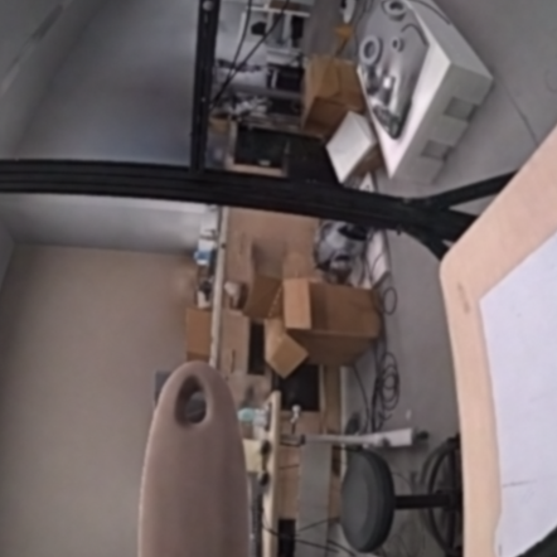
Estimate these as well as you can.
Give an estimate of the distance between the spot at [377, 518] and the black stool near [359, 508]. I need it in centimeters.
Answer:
10 centimetres
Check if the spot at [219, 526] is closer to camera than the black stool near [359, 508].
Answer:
yes
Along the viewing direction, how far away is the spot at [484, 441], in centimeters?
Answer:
41 centimetres
